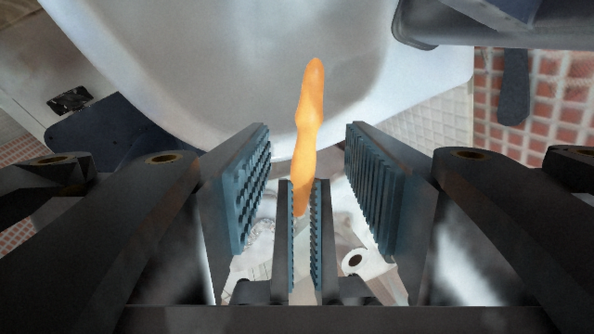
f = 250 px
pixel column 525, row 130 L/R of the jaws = right
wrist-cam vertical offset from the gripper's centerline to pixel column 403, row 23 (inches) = 3.0 up
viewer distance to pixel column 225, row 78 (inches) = 10.5
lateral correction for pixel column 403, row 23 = right
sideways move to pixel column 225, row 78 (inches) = 3.4 left
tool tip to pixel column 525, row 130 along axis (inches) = 6.3
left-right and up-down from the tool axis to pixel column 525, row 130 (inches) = 9.3 right / 0.9 down
